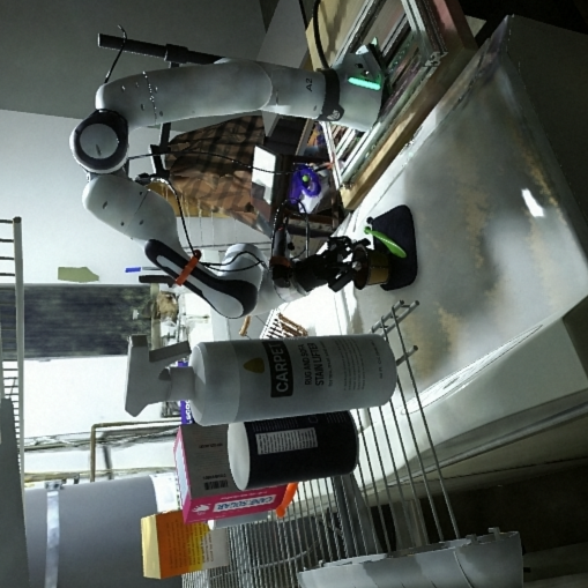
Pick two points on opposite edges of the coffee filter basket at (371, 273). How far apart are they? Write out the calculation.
Actual size ≈ 7.8 cm
Endpoints: (370, 248), (372, 286)
Size in the image = √((372 − 370)² + (286 − 248)²) = 38 px
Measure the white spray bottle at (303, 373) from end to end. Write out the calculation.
Actual size ≈ 20.7 cm
Endpoints: (195, 384), (396, 364)
Size in the image = √((396 − 195)² + (384 − 364)²) = 202 px
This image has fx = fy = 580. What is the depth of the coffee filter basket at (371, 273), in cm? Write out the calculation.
Distance from the camera = focal length × actual size ÷ size in the image = 580 × 7.8 ÷ 38 = 119.1 cm
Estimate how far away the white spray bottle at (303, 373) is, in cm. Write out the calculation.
Distance from the camera = focal length × actual size ÷ size in the image = 580 × 20.7 ÷ 202 = 59.4 cm
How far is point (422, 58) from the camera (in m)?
1.256
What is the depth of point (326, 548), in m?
1.876
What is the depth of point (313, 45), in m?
1.935
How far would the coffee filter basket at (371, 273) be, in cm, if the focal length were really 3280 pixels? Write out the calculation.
Distance from the camera = focal length × actual size ÷ size in the image = 3280 × 7.8 ÷ 38 = 673.3 cm
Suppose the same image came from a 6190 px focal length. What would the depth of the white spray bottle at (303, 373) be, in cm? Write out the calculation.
Distance from the camera = focal length × actual size ÷ size in the image = 6190 × 20.7 ÷ 202 = 634.3 cm
